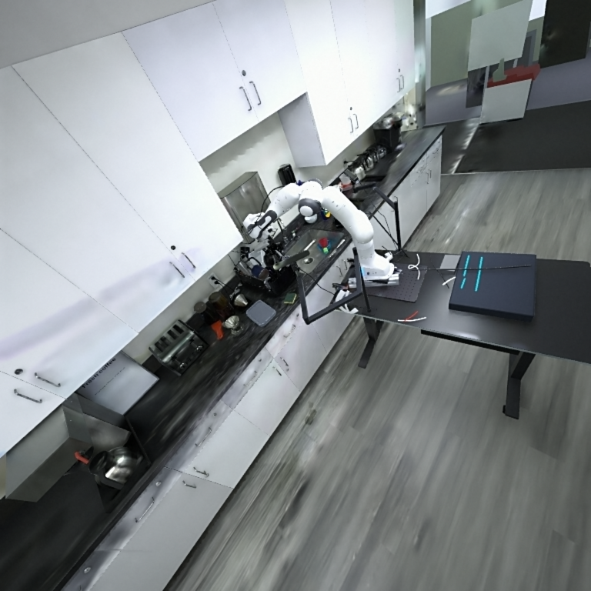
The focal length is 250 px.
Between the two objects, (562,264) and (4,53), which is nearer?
(4,53)

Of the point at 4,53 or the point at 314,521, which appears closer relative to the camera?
the point at 4,53

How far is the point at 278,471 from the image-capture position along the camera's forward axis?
1859 mm

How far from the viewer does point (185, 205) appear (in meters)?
1.309

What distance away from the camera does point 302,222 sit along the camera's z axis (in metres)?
2.412

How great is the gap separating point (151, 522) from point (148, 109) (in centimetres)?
203.6

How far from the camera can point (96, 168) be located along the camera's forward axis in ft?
3.358

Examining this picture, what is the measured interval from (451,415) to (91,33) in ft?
8.710

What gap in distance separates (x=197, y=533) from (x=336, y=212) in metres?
2.165

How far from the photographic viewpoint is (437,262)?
1588 mm

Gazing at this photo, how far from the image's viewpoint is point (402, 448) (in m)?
1.692

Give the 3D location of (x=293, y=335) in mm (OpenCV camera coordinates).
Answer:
(-14, 291, 1815)

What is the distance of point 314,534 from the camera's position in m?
1.554

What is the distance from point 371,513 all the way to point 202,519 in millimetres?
1072

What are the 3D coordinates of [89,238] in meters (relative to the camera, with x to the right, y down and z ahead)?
(-0.869, -0.242, 1.066)

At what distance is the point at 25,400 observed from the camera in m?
1.053

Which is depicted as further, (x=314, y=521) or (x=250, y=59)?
(x=314, y=521)
